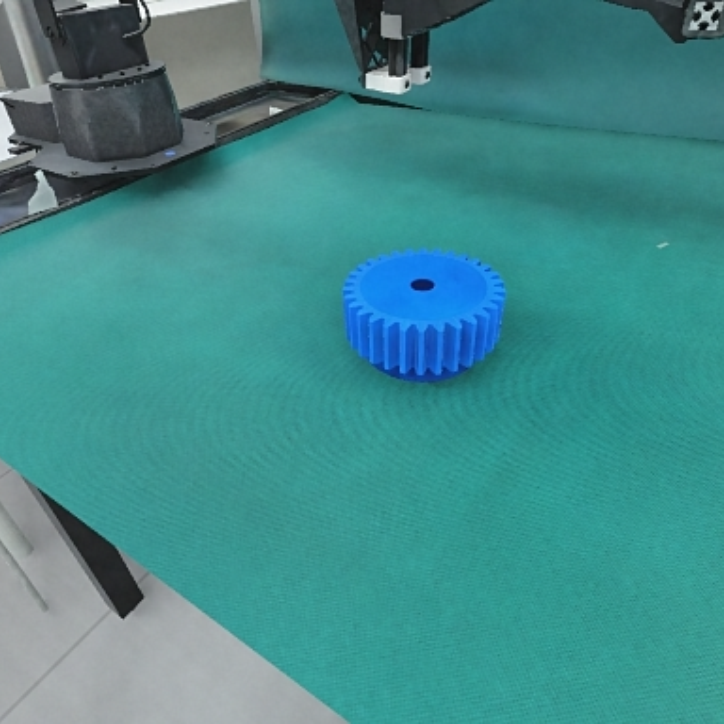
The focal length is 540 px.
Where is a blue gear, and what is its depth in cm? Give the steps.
Pixel: (387, 317)
Endpoints: (345, 315), (501, 315)
Span in the image = 501 − 345 = 156 px
Physical span ≈ 8.9 cm
Depth = focal length × physical span ÷ span in the image = 540 × 8.9 ÷ 156 = 30.8 cm
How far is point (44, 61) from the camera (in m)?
1.369
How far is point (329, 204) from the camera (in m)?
0.555
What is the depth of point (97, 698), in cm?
88.6
